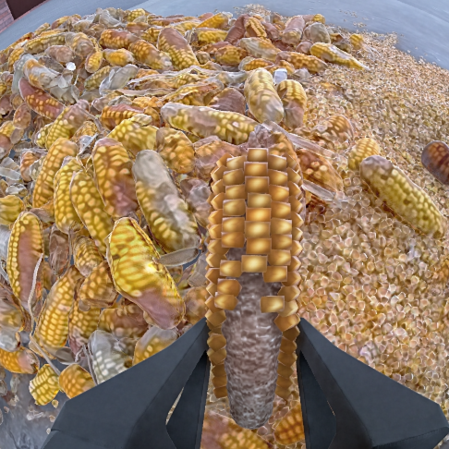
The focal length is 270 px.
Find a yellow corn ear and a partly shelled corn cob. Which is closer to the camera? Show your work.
Yellow corn ear: at (154, 295), depth ≈ 15.9 cm
Partly shelled corn cob: at (259, 241), depth ≈ 8.9 cm
Comparison: 8.9 < 15.9
Answer: partly shelled corn cob
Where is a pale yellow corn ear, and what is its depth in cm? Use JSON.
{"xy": [261, 91], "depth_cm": 22.6}
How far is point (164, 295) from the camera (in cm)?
16.0
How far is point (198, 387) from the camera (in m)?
0.09
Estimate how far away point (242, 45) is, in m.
0.35
